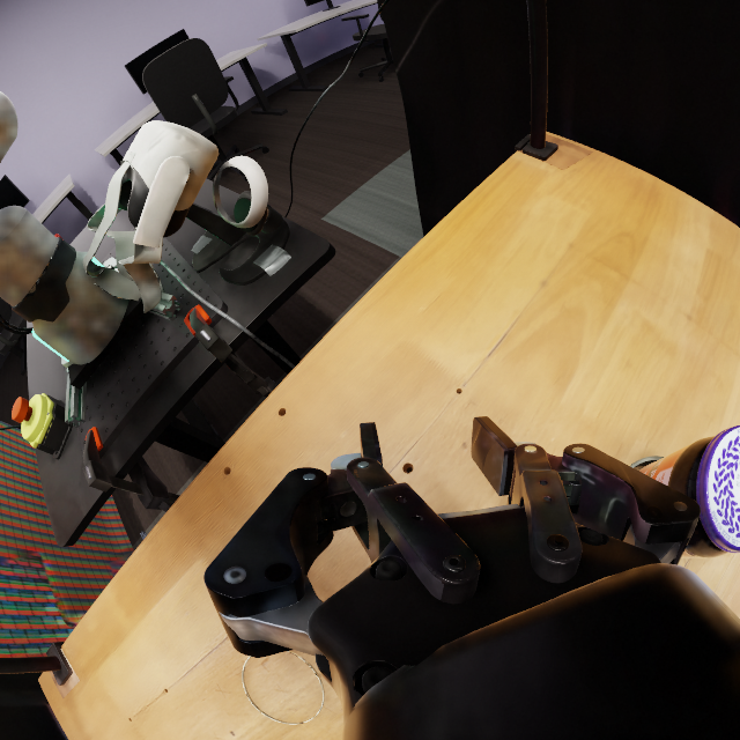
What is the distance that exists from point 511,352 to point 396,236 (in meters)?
1.42

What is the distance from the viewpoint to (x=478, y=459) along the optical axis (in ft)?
0.52

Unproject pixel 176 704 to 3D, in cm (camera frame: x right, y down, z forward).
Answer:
(-19.9, 34.4, 22.1)

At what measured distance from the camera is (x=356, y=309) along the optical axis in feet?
1.21

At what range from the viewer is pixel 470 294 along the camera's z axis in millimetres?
343

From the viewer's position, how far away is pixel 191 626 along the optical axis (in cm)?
26.1

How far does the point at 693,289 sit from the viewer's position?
278mm

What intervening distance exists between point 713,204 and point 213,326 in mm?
739

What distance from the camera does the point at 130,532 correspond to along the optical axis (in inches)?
50.04

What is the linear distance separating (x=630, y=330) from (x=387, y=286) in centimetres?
25.1

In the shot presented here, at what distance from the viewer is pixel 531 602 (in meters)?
0.06

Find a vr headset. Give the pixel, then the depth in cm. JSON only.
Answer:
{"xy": [145, 189], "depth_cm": 30.0}

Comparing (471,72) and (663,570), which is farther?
(471,72)

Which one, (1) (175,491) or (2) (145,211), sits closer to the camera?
(2) (145,211)

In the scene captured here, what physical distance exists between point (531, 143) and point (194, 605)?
69.4 cm

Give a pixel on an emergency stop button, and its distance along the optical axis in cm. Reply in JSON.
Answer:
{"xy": [36, 417], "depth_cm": 38.9}

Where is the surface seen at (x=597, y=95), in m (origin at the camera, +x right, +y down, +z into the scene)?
(0.328, -0.397, 0.346)

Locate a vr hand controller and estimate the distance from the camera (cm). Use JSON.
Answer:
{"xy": [246, 204], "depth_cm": 40.4}

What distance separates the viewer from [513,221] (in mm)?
372

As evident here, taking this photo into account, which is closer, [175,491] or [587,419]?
[587,419]
